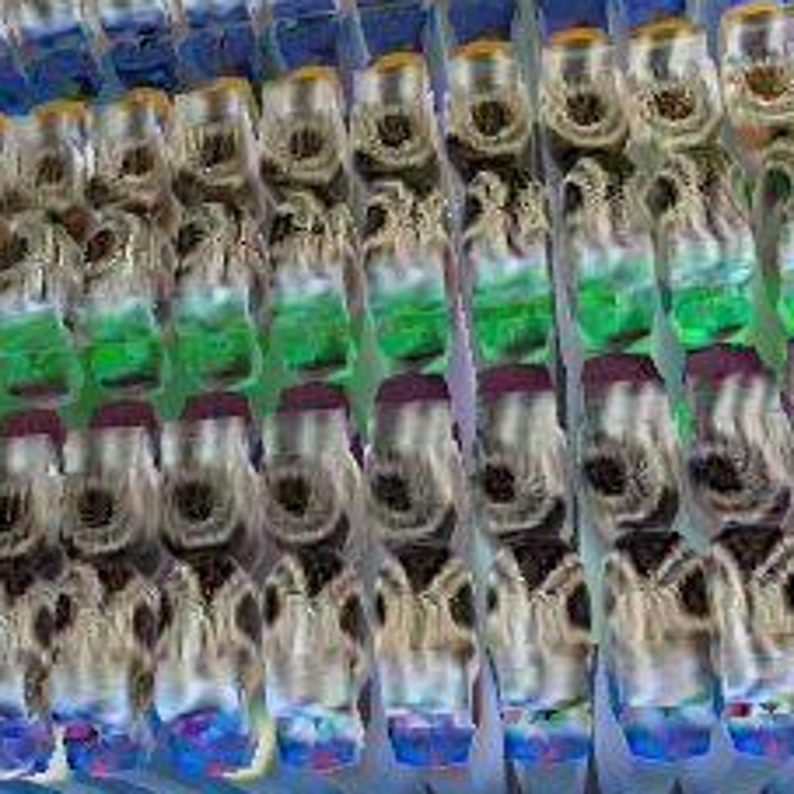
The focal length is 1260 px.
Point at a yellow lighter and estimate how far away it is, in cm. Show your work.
Pixel: (662, 106)
Edges: (629, 99), (719, 94)
Size in the image = sqrt((719 - 629)^2 + (99 - 94)^2) = 90 px
Physical size ≈ 1.1 cm
Depth = focal length * physical size / size in the image = 1260 * 1.1 / 90 = 15.4 cm
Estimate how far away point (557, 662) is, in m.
0.13
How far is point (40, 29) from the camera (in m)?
0.19
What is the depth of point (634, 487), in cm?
14.3
